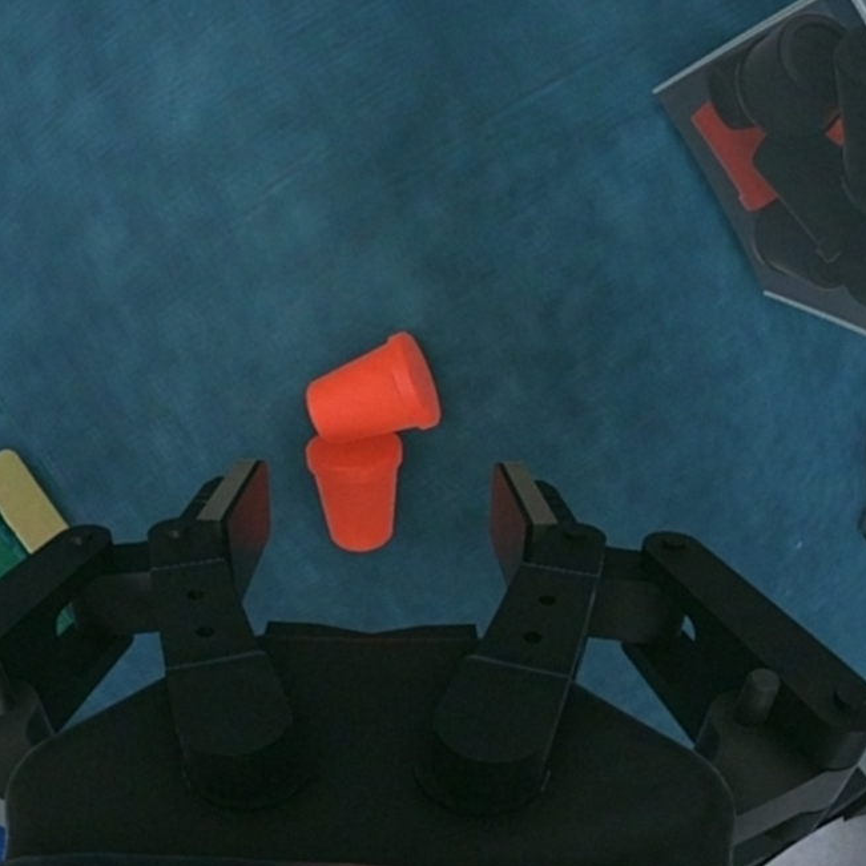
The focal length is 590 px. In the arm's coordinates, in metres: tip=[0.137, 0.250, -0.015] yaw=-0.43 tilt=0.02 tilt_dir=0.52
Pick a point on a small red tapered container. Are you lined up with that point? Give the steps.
Small red tapered container: pixel (359, 482)
Where the gripper would land: (379, 469)
Error right in the image ≈ -0.005 m
Error up in the image ≈ -0.003 m
Image right, in the arm's axes = (cos(yaw), sin(yaw)) = (cos(-0.43), sin(-0.43)) = (0.909, -0.417)
Image up, in the arm's axes = (-sin(yaw), cos(yaw)) = (0.417, 0.909)
Move = error right × image right + error up × image up = -0.005 × (0.909, -0.417) + (-0.003) × (0.417, 0.909) = (-0.006, -0.001) m
New position = tip + move = (0.137, 0.250) + (-0.006, -0.001) = (0.131, 0.249) m
Distance to move = √((-0.006)² + (-0.001)²) = 0.006 m
Lined up (within 0.02 m)? 0.006 < 0.02, so yes
